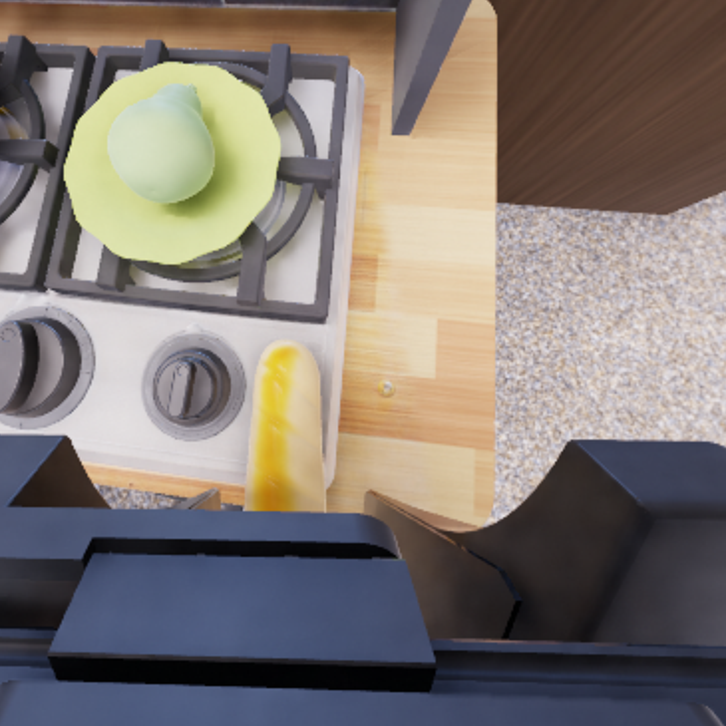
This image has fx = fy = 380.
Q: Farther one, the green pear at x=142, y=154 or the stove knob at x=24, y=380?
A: stove knob
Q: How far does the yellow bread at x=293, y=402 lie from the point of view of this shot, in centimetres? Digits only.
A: 15.1
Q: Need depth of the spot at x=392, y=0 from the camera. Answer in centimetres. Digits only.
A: 18.7
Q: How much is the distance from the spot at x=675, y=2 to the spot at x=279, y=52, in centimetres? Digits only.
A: 41.0
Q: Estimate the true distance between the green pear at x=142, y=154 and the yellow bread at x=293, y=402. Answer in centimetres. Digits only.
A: 10.9
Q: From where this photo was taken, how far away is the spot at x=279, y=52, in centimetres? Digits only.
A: 15.1
